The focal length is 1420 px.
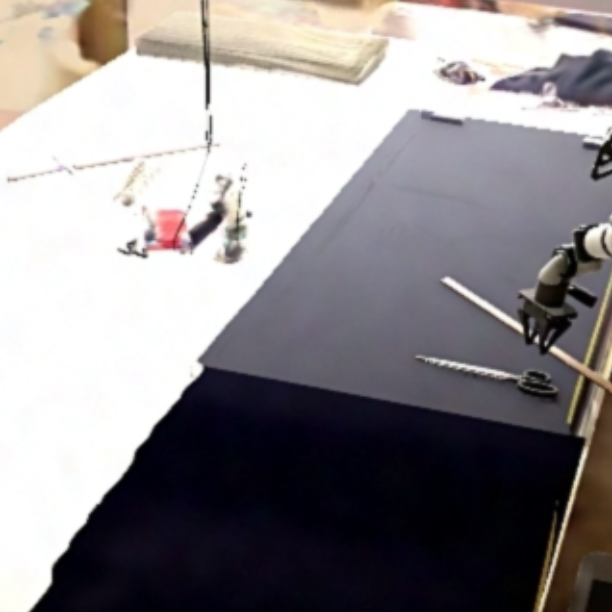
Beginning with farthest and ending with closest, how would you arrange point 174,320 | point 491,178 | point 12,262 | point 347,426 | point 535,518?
point 491,178, point 12,262, point 174,320, point 347,426, point 535,518

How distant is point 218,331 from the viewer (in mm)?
2852

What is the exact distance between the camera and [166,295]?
3043 millimetres

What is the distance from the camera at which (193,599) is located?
6.862 feet

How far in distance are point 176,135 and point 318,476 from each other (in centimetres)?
170.1

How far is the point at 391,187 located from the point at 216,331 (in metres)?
0.830

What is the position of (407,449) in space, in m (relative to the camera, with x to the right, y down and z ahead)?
(0.177, 0.251, 2.483)

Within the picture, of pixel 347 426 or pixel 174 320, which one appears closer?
pixel 347 426

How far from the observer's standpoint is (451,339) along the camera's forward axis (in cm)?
284.0

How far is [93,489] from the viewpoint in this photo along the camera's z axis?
2394 millimetres

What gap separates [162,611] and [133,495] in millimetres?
346

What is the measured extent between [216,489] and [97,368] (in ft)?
1.576

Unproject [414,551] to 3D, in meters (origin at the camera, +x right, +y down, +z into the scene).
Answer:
(0.173, 0.390, 2.251)

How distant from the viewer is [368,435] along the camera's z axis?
8.259 ft

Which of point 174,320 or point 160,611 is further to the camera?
point 174,320

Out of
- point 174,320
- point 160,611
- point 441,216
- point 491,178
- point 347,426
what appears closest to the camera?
point 160,611

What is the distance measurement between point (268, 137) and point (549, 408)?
156.1 centimetres

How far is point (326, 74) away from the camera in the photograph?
4.354 meters

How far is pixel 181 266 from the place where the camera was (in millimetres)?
3172

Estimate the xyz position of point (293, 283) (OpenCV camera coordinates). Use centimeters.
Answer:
(-2.6, -4.7, 304.4)

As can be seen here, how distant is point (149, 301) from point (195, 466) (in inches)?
25.70

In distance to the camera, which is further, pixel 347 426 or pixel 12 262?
pixel 12 262

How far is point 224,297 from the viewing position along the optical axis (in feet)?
9.986
